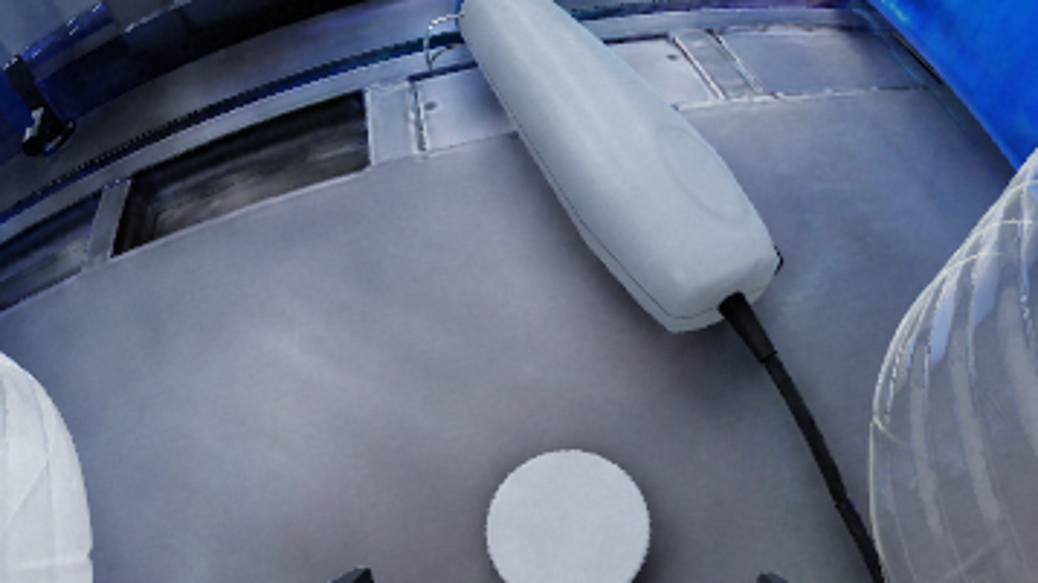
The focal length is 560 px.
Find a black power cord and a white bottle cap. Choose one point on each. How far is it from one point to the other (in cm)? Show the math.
Black power cord: at (784, 378), depth ≈ 15.7 cm
White bottle cap: at (546, 526), depth ≈ 14.9 cm
Offset across the image ≈ 8.0 cm
Depth offset = 15.7 - 14.9 = 0.8 cm
Straight-line distance = √(offset across the image² + depth offset²) = √(8.0² + 0.8²) = 8.0 cm
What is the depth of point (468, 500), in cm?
16.5
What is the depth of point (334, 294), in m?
0.200
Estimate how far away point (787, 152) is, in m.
0.235
